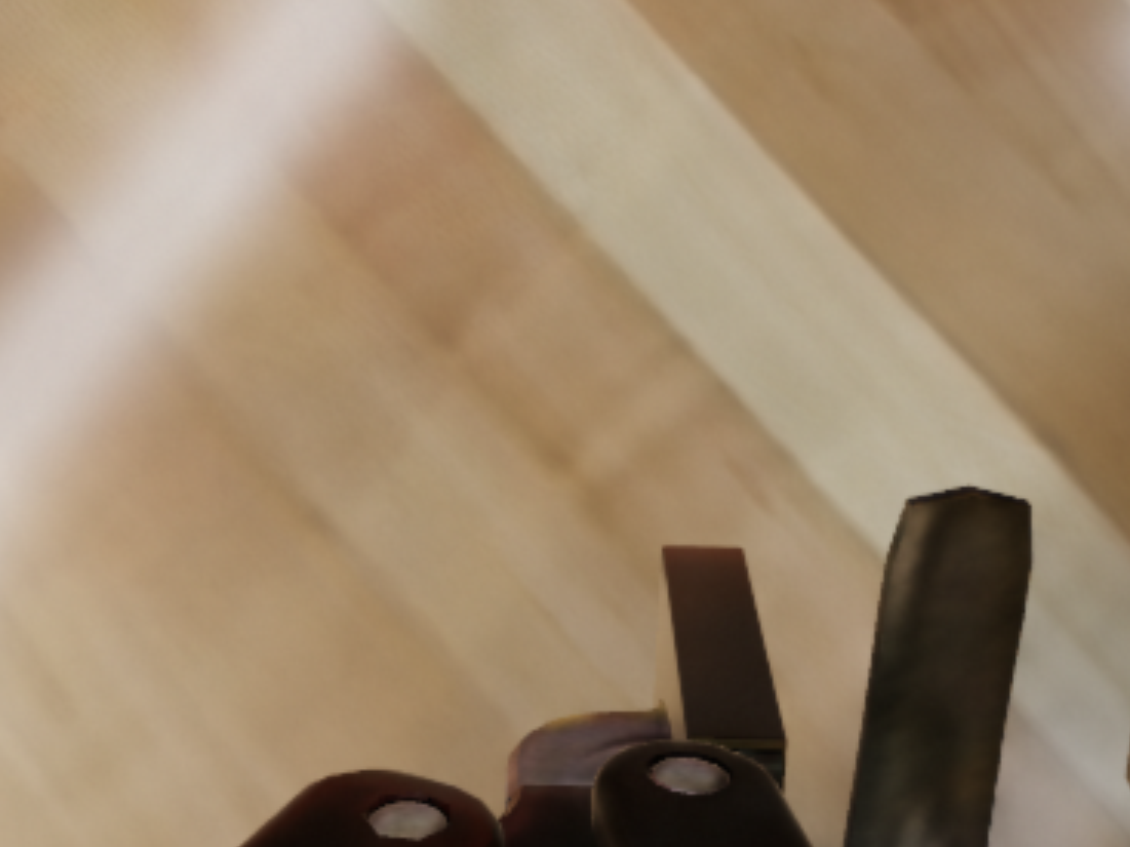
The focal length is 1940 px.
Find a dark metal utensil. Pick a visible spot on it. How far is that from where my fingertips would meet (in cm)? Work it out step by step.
Where the fingertips would meet: at (932, 658), depth ≈ 16.9 cm
Dark metal utensil: at (934, 595), depth ≈ 16.3 cm
Ahead = object depth − fingertip depth = 16.3 − 16.9 = -0.6 cm
Right of the fingertips ≈ -0.1 cm
Down from the fingertips ≈ -0.6 cm
Straight-line distance = √(ahead² + right² + down²) = √((-0.6)² + (-0.1)² + (-0.6)²) = 0.9 cm
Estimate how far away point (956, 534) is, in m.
0.161
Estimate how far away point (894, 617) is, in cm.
16.3
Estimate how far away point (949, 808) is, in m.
0.172
